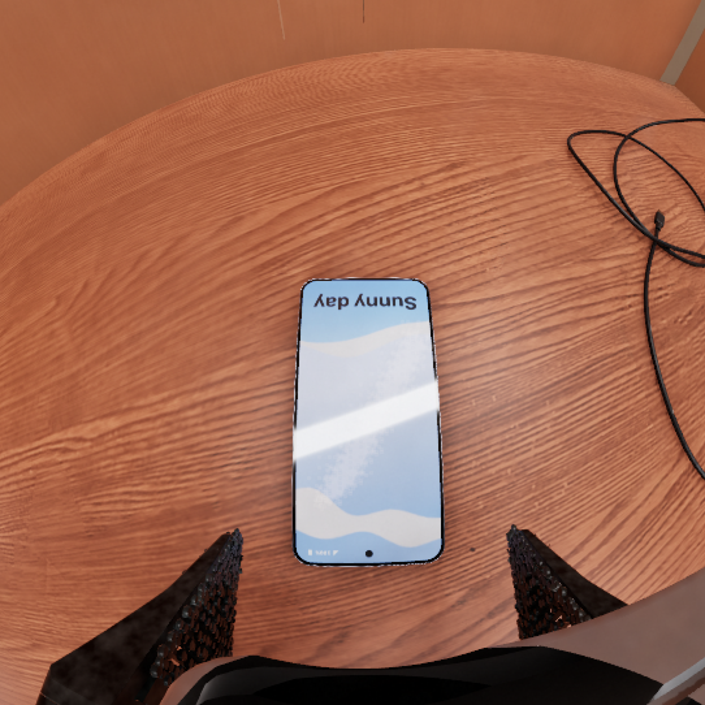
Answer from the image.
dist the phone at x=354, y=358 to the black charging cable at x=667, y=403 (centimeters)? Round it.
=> The distance is about 22 centimeters.
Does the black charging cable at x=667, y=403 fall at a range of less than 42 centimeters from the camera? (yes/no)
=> Yes.
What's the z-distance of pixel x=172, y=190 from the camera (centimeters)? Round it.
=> Roughly 26 centimeters from the viewpoint.
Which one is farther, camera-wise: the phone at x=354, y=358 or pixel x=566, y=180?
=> It would be pixel x=566, y=180.
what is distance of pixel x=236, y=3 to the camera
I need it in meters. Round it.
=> Close to 0.23 meters.
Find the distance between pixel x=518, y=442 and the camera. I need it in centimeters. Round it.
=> Roughly 18 centimeters.
